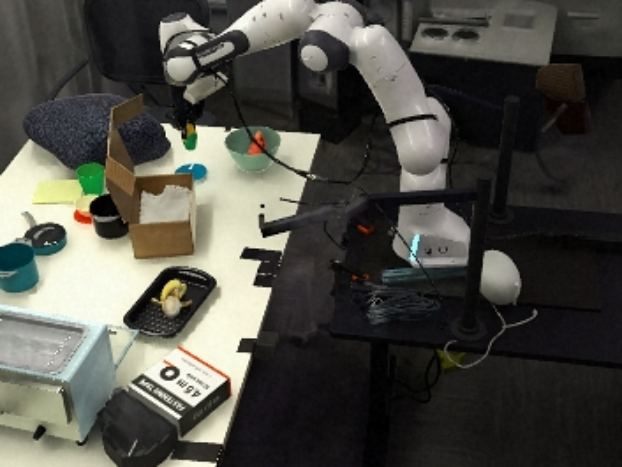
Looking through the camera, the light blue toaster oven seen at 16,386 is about 1.87 m away.
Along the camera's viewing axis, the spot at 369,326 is 2.33 m out.
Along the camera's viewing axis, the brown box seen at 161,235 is 2.43 m out.
